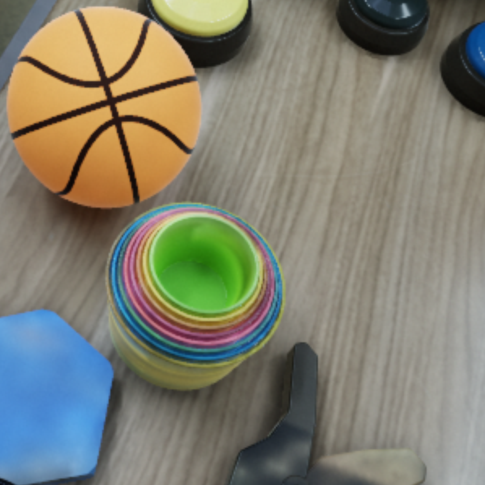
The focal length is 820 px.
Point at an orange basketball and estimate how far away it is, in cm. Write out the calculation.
Position in the image: (138, 111)
Edges: (103, 6), (103, 207)
Size in the image = 207 - 6 = 201 px
True size: about 10.9 cm
Distance = focal length * true size / size in the image = 820 * 10.9 / 201 = 44.5 cm
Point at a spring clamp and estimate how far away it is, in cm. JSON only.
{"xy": [393, 474], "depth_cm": 43.0}
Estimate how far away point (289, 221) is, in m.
0.520
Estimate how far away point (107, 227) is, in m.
0.495
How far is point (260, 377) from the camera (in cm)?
46.4
